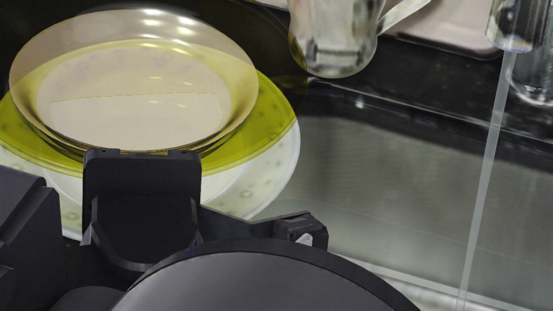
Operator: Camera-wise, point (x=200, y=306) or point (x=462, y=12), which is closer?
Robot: Point (x=200, y=306).
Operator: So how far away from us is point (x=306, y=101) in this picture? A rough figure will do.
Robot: 1.2 m.
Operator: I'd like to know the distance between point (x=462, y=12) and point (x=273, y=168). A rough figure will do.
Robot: 0.2 m.
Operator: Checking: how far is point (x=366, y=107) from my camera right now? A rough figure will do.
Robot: 1.2 m.
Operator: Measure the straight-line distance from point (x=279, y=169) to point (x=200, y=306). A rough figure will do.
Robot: 0.7 m.
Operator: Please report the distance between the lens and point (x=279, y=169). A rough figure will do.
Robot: 1.1 m.
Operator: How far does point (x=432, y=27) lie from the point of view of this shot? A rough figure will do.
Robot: 1.2 m.
